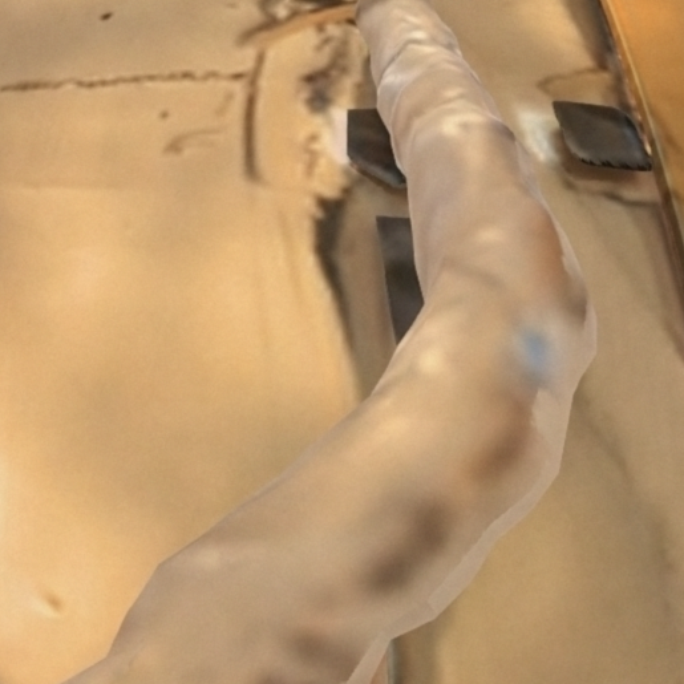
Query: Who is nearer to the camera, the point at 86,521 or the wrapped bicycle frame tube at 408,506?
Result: wrapped bicycle frame tube at 408,506
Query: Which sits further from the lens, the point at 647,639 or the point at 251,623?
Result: point at 647,639
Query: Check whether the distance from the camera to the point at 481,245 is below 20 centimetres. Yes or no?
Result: Yes
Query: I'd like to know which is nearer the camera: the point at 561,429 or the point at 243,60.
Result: point at 561,429
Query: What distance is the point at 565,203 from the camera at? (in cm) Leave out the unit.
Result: 22.3
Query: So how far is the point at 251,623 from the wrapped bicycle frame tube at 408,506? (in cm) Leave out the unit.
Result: 2.9
